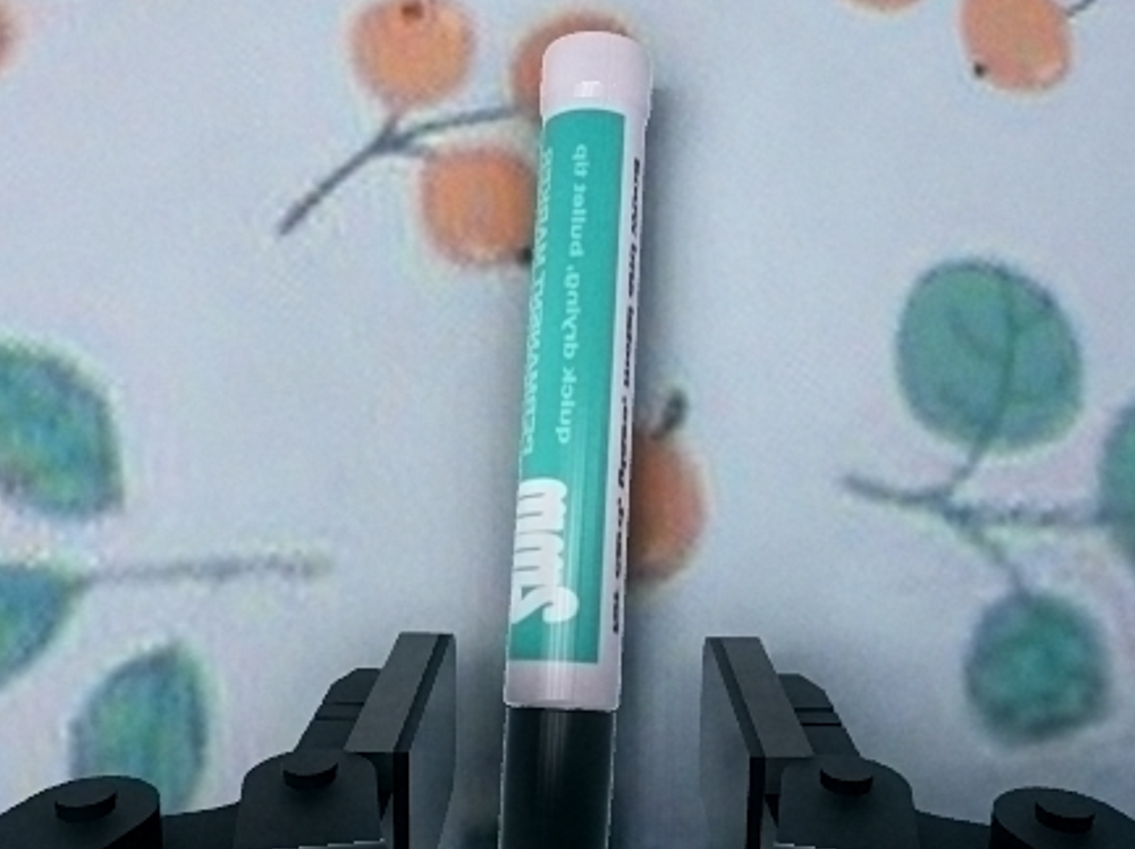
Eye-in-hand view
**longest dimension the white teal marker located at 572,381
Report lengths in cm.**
About 10.0 cm

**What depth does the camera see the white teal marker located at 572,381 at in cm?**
About 16.7 cm

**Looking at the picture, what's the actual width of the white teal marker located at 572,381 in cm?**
About 1.6 cm

